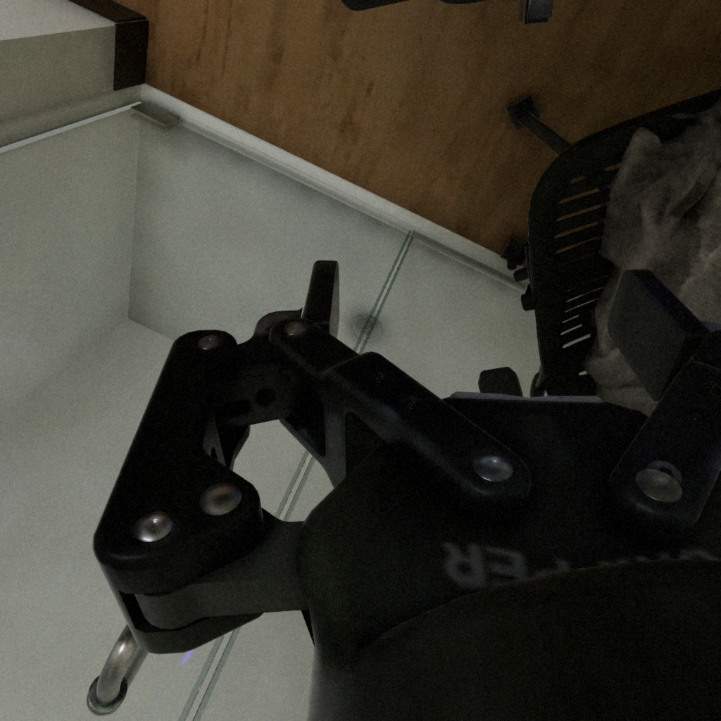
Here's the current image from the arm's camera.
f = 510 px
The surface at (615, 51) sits 99.9cm from the camera.
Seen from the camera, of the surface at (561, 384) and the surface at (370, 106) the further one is the surface at (370, 106).
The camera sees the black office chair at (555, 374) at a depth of 88.6cm.
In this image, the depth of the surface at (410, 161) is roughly 122.6cm.
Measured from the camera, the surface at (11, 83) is 92.6cm away.
